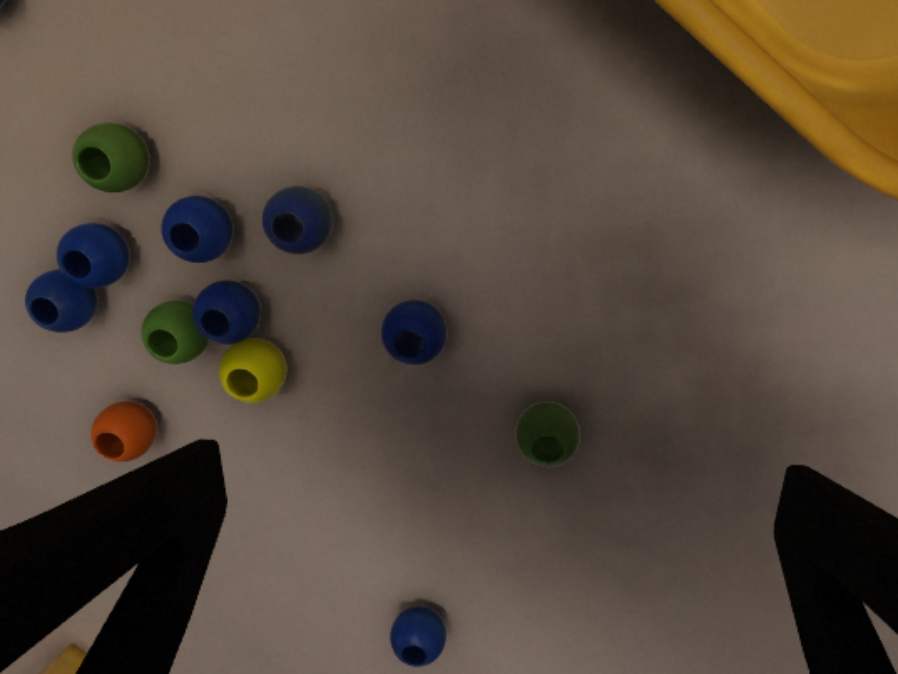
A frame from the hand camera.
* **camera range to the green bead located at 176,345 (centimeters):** 20.5
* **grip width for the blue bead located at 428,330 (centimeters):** 1.8
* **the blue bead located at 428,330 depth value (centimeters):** 18.9
